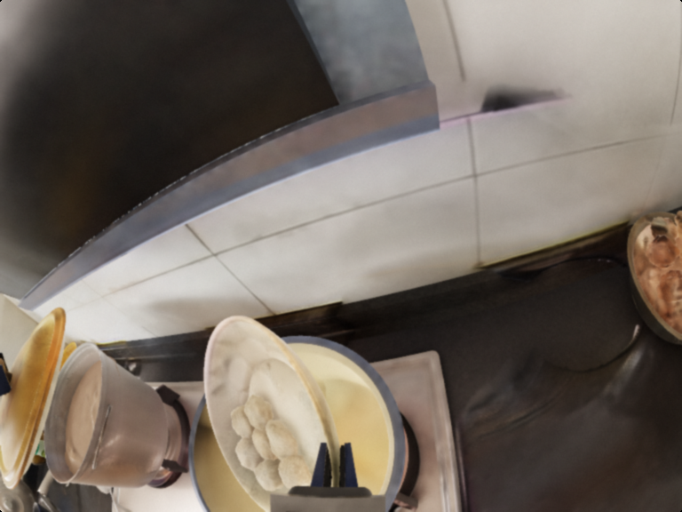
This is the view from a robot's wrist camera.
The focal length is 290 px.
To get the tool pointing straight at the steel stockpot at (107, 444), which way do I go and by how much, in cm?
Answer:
Left by 31.4 centimetres; down by 12.2 centimetres.
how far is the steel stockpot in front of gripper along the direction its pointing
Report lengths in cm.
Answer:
~11.8 centimetres.
